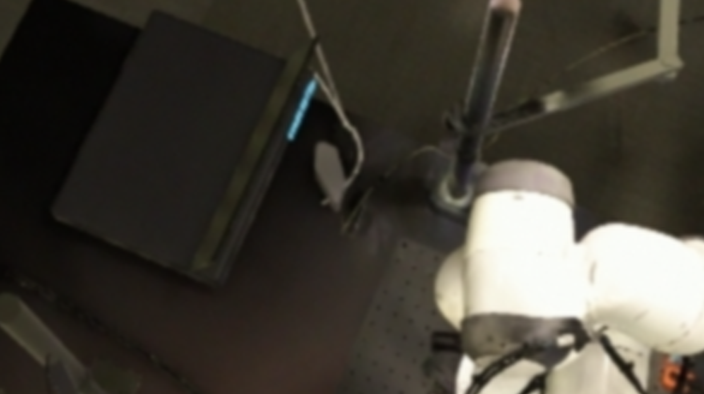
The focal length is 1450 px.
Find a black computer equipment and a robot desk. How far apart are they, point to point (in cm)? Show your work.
Black computer equipment: at (181, 171), depth ≈ 217.4 cm
Robot desk: at (364, 339), depth ≈ 211.8 cm
Difference in the image plane ≈ 36.1 cm
Depth difference = 217.4 - 211.8 = 5.6 cm
Distance = √(difference in the image plane² + depth difference²) = √(36.1² + 5.6²) = 36.5 cm
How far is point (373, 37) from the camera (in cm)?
337.3
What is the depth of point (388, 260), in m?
2.174
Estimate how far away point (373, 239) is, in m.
2.188
